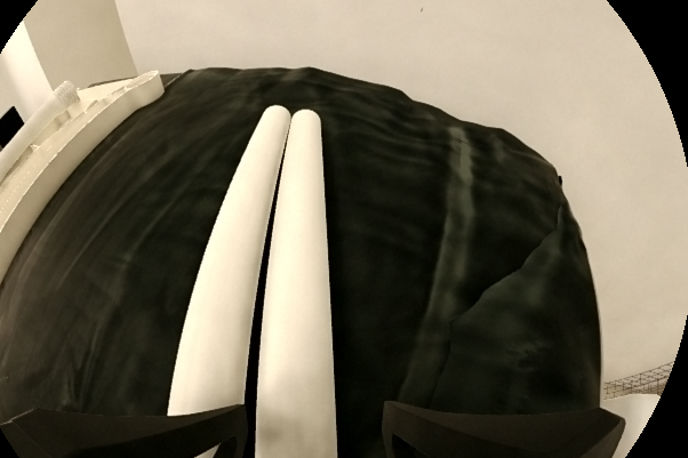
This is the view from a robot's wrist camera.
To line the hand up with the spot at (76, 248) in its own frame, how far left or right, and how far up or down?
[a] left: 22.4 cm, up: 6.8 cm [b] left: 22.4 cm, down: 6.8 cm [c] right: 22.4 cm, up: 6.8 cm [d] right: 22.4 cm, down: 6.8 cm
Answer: a
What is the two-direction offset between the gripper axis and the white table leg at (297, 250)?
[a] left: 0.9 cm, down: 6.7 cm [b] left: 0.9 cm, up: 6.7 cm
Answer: b
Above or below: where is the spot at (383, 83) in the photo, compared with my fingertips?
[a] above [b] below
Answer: a
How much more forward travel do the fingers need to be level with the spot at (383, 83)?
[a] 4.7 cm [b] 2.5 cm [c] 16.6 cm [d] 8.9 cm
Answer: c
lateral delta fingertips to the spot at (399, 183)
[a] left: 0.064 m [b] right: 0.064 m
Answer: b
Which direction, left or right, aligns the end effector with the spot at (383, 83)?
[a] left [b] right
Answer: b
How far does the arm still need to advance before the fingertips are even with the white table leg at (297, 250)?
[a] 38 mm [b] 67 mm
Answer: a
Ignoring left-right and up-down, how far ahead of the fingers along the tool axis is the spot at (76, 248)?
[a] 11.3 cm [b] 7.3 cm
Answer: b
